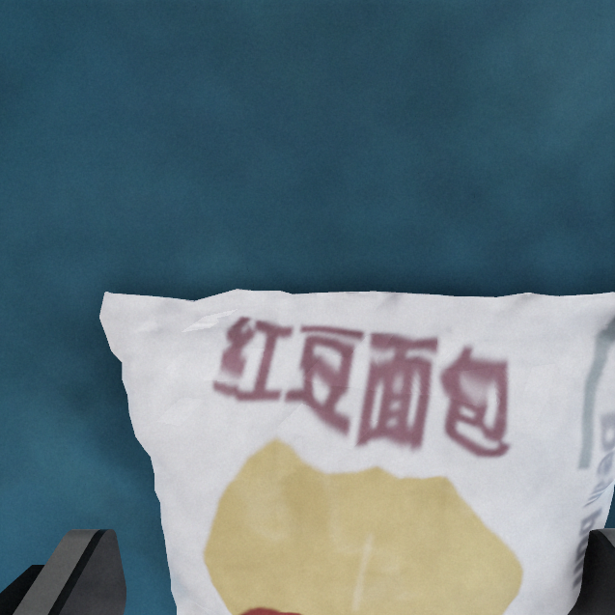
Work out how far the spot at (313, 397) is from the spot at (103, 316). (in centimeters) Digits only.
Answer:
3.5
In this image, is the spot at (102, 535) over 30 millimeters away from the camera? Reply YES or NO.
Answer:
YES
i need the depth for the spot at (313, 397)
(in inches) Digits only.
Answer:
2.6
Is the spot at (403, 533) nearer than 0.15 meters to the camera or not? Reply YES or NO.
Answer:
YES
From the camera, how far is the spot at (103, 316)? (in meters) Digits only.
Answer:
0.066
